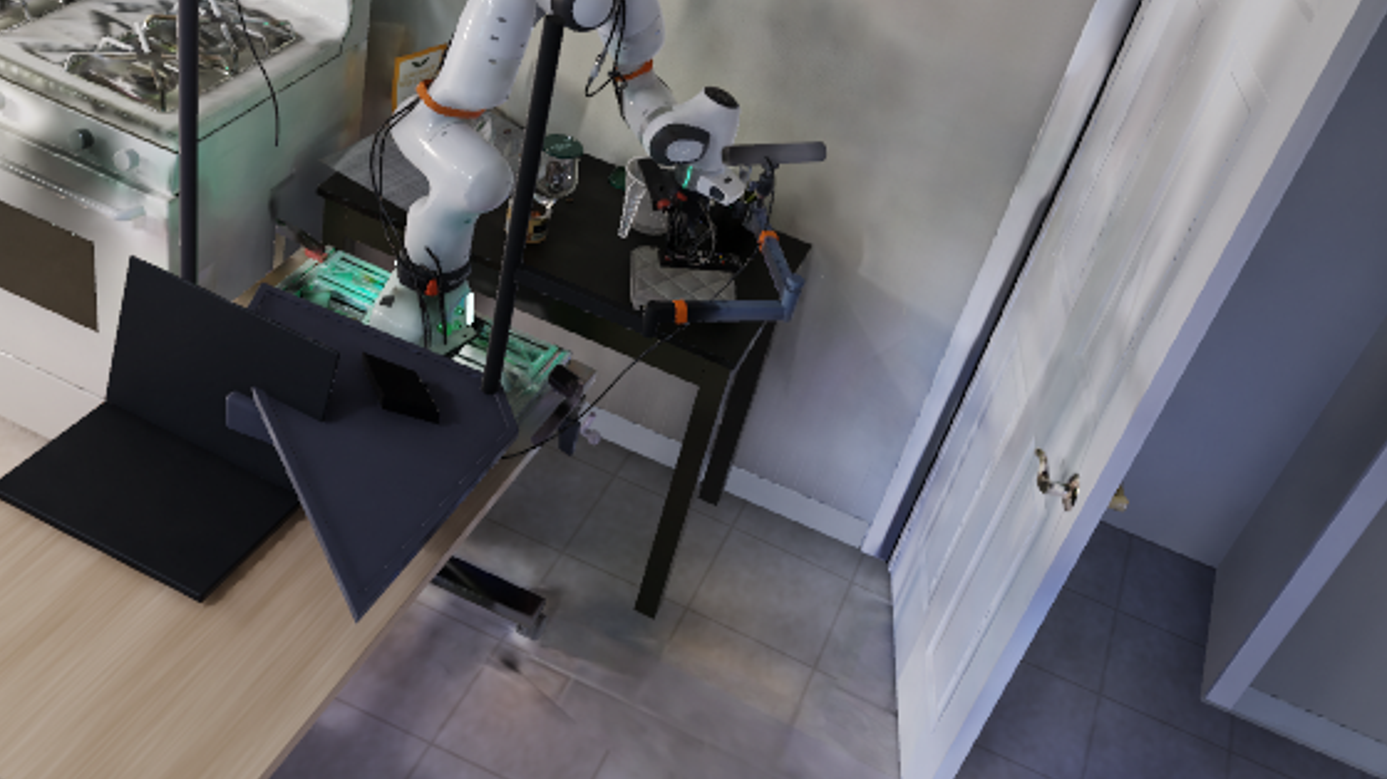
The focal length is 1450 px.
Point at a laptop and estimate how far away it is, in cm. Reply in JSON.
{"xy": [155, 455], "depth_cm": 220.2}
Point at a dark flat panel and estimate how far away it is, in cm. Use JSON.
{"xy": [393, 494], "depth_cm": 206.7}
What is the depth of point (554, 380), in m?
2.48
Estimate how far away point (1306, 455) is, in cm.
340.1
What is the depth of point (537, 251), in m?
2.84
